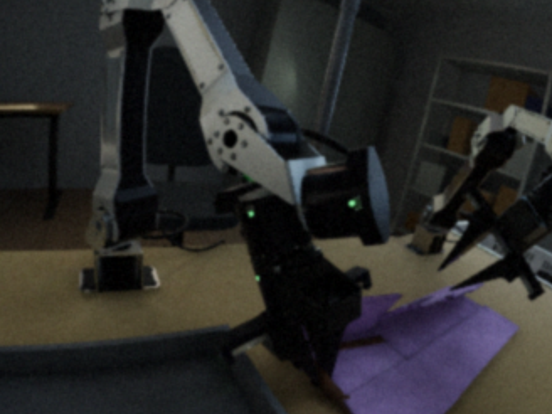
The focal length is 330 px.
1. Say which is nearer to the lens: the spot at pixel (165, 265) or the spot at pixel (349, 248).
the spot at pixel (165, 265)
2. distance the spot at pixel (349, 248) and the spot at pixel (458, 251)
13.9 inches
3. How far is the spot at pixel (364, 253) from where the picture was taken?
27.0 inches
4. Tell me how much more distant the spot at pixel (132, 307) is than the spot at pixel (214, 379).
3.3 inches
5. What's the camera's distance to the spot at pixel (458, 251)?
13.8 inches
